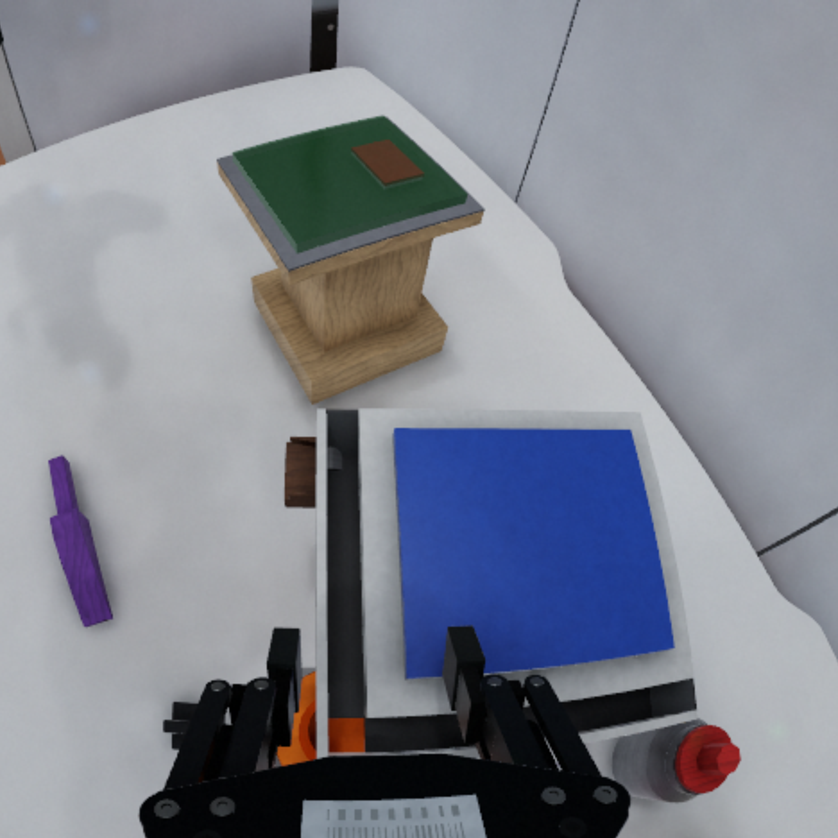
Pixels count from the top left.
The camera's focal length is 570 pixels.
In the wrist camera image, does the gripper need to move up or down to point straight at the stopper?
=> down
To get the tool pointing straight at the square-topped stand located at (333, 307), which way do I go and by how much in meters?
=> left 0.015 metres, up 0.091 metres
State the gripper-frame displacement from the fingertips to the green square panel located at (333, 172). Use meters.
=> left 0.014 metres, up 0.168 metres, forward 0.189 metres
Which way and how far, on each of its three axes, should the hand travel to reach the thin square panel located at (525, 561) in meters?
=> right 0.057 metres, up 0.006 metres, forward 0.046 metres
